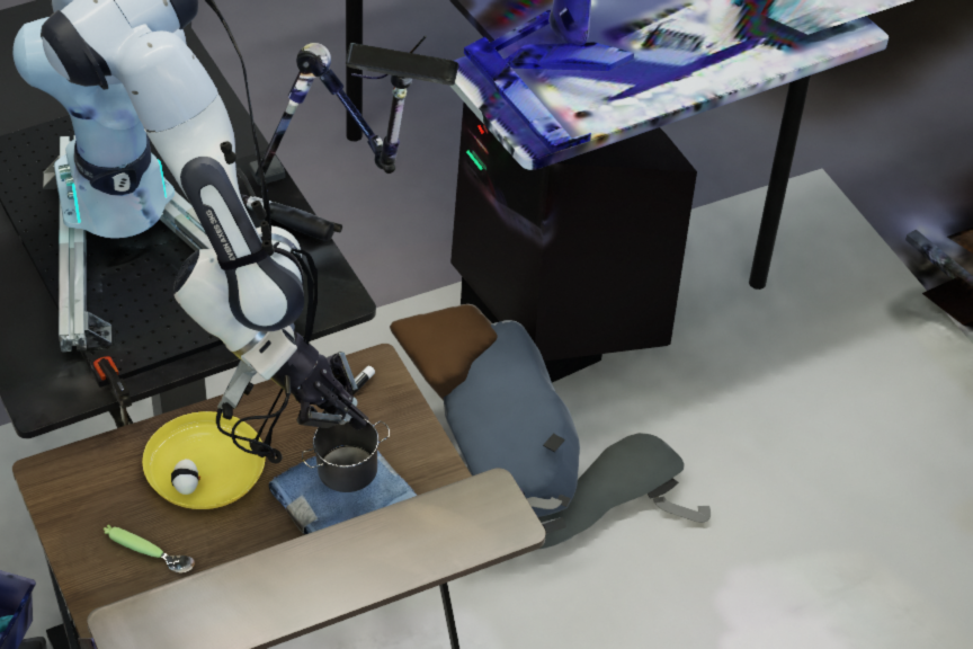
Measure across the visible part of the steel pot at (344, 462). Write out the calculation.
Actual span: about 9.8 cm
Edges: (313, 440), (377, 462)
Span in the image = sqrt((377 - 313)^2 + (462 - 440)^2) = 68 px
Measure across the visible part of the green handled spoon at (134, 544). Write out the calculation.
Actual span: about 14.3 cm
Edges: (104, 532), (191, 567)
Span in the image = sqrt((191 - 104)^2 + (567 - 532)^2) = 94 px
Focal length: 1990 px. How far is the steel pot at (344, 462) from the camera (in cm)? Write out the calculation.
Distance from the camera = focal length * actual span / span in the image = 1990 * 9.8 / 68 = 286.8 cm
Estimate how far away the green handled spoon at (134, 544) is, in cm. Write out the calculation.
Distance from the camera = focal length * actual span / span in the image = 1990 * 14.3 / 94 = 302.7 cm
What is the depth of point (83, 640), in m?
2.728
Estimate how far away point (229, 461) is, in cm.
300.4
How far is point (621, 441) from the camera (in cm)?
388.8
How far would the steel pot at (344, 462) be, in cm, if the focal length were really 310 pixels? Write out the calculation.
Distance from the camera = focal length * actual span / span in the image = 310 * 9.8 / 68 = 44.7 cm
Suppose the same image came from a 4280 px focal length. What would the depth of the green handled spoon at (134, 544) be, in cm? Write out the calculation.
Distance from the camera = focal length * actual span / span in the image = 4280 * 14.3 / 94 = 651.1 cm
